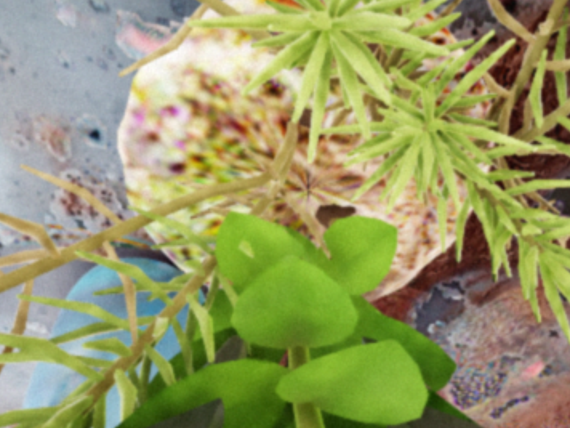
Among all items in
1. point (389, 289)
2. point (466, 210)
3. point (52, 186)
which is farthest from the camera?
point (52, 186)

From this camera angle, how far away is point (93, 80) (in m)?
0.261

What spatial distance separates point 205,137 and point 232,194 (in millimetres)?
50

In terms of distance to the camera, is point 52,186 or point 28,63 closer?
point 28,63

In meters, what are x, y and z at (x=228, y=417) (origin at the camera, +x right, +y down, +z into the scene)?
(-0.009, 0.032, 0.083)

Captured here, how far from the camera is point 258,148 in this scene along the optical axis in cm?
18.3

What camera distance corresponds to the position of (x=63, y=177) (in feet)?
0.945

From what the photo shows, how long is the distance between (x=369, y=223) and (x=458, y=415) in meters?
0.060

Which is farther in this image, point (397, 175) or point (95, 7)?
point (95, 7)

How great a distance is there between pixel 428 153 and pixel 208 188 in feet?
0.179

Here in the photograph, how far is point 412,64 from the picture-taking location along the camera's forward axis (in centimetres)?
12.6

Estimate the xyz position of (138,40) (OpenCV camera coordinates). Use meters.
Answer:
(-0.068, -0.080, 0.247)

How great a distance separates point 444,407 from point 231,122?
0.126 meters

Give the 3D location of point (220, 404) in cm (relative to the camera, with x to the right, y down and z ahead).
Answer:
(-1.0, 2.9, 7.9)

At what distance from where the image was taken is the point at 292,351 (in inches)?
4.23

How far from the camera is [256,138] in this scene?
0.593ft

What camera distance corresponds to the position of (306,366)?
6.1 cm

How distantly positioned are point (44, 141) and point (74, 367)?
0.726ft

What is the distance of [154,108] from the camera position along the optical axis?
17.7 cm

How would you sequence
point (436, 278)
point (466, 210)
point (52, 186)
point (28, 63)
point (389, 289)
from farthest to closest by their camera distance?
point (436, 278) > point (52, 186) > point (28, 63) > point (389, 289) > point (466, 210)

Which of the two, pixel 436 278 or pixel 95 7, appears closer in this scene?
pixel 95 7

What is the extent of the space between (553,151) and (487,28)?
129 millimetres

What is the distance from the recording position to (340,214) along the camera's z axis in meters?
0.198
